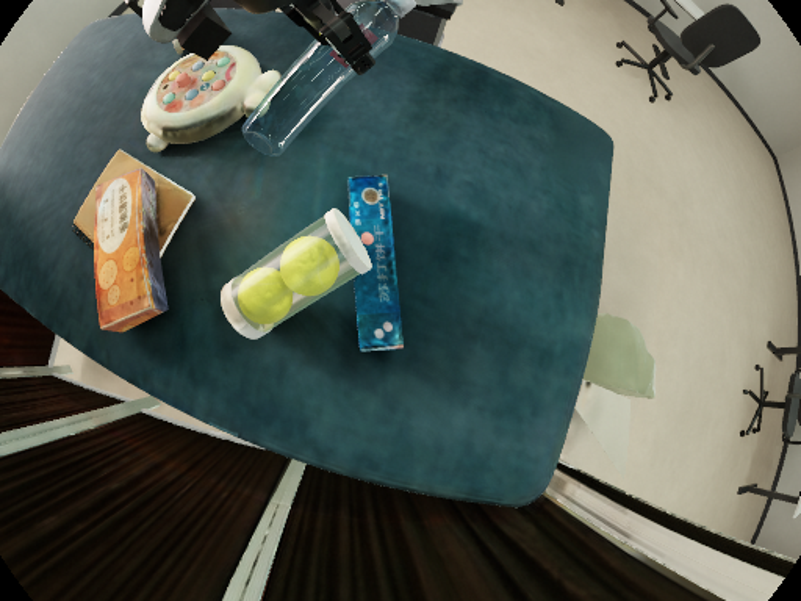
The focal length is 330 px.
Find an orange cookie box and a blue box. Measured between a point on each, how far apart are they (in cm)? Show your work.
Orange cookie box: pixel (127, 219), depth ≈ 30.6 cm
Blue box: pixel (373, 312), depth ≈ 35.6 cm
Gap across the image ≈ 33.9 cm
Depth gap = 35.6 - 30.6 = 5.0 cm
Distance = √(gap across the image² + depth gap²) = √(33.9² + 5.0²) = 34.3 cm
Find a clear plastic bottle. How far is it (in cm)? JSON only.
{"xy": [310, 74], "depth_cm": 25.0}
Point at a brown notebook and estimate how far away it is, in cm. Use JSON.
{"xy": [171, 205], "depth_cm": 36.4}
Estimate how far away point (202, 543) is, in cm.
36.9
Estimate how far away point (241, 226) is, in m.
0.39
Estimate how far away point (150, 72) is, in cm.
38.4
